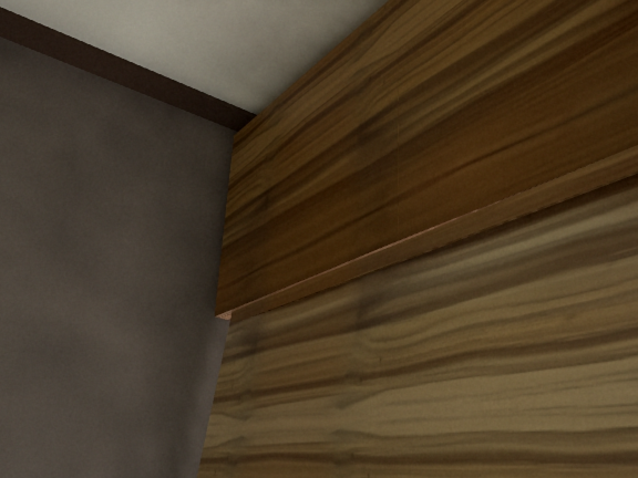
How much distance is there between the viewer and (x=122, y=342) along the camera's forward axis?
4.573 ft

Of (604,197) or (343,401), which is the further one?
(343,401)

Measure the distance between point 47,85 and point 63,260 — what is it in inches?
16.35

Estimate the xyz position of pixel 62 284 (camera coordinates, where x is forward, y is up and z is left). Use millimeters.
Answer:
(1356, -98, 547)

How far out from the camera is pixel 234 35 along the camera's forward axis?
138.9 cm

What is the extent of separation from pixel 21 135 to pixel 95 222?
24.6cm

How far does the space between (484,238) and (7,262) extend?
96.7cm

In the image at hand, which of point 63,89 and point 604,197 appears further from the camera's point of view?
point 63,89

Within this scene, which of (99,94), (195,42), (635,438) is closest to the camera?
(635,438)

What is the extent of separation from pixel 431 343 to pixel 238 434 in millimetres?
528

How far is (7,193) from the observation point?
4.409ft

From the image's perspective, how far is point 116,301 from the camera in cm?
141.2

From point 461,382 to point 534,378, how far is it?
113 millimetres

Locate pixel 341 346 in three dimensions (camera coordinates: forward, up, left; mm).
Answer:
(1072, -182, -38)

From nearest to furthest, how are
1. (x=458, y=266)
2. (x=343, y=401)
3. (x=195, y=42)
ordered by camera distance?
(x=458, y=266), (x=343, y=401), (x=195, y=42)

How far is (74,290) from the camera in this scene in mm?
1367

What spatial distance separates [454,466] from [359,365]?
0.262m

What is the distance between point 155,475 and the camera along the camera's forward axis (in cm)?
135.5

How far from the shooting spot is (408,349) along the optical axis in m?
0.934

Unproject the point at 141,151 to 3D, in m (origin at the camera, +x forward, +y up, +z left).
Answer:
(1.550, 0.214, 0.433)

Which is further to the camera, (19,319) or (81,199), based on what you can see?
(81,199)

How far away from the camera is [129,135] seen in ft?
5.062

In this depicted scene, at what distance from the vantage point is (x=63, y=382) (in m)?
1.303
